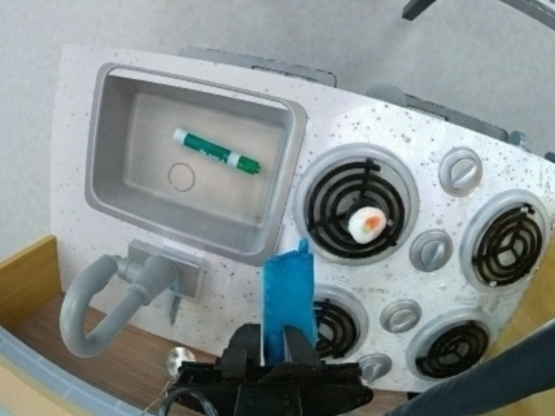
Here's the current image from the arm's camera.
Input: How far to the left or right of where the gripper is pointing is the stove knob at pixel (401, 320)? Use a full sentence.
Output: The off-center distance of the stove knob at pixel (401, 320) from the gripper centerline is 15.3 cm to the right.
Input: my fingertips and the green marker at pixel (208, 148): how far apart? Use a full sentence.
Output: The green marker at pixel (208, 148) sits 25.5 cm from the gripper's fingertips.
Input: Must the end effector translate rightward to align with the tap spout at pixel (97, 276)? Write 1 for yes and 0 for no.
Output: 0
Input: If I'm looking through this camera, how far away is the tap spout? Use a full sentence.
Output: The estimated depth of the tap spout from the camera is 20.5 cm.
Input: Using the camera on my hand, how far up or down is the tap spout from where I point? Use a full sentence.
Output: According to the wrist camera, the tap spout sits relative to the claw's center line at 3.3 cm up.
